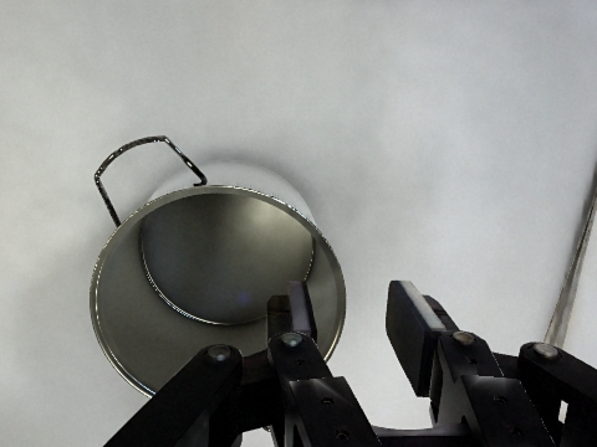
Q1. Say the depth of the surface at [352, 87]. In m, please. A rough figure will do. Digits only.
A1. 0.23

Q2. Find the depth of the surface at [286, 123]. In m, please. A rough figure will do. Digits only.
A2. 0.23

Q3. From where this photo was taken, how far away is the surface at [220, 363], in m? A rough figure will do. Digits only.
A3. 0.12

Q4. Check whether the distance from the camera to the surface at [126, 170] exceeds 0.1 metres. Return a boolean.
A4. True

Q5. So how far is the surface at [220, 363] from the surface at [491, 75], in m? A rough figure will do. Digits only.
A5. 0.19

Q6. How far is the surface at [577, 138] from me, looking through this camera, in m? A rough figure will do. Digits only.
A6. 0.25

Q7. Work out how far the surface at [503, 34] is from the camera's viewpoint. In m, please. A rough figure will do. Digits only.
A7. 0.23

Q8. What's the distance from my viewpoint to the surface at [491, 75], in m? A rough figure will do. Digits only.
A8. 0.23

